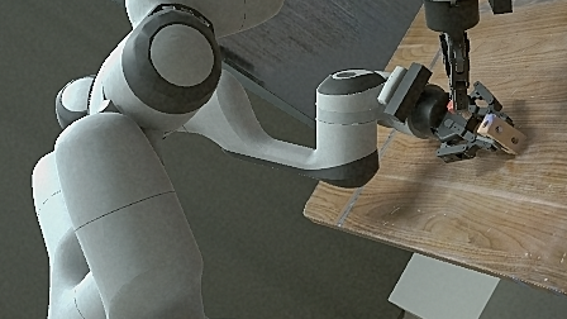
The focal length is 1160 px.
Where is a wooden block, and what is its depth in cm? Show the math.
Location: (515, 138)
Opposite edges: (483, 121), (521, 147)
Size in pixels = √((521 − 483)² + (147 − 121)²) = 46 px
Real size ≈ 6.7 cm
Distance = focal length × real size / size in pixels = 1160 × 6.7 / 46 = 169.0 cm
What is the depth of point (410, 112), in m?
1.784
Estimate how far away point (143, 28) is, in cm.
118.2
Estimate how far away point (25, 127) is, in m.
3.137
